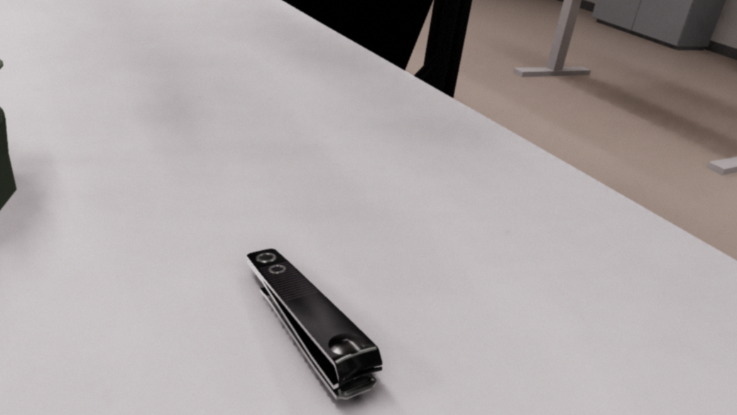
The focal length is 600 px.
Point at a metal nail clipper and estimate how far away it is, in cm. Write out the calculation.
Position in the image: (327, 341)
Opposite edges: (291, 335), (333, 303)
Span in pixels = √((333 − 291)² + (335 − 303)²) = 53 px
True span ≈ 1.2 cm
Depth = focal length × true span / span in pixels = 600 × 1.2 / 53 = 13.6 cm
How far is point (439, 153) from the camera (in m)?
0.260
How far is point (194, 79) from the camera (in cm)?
29.1
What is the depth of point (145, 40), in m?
0.333
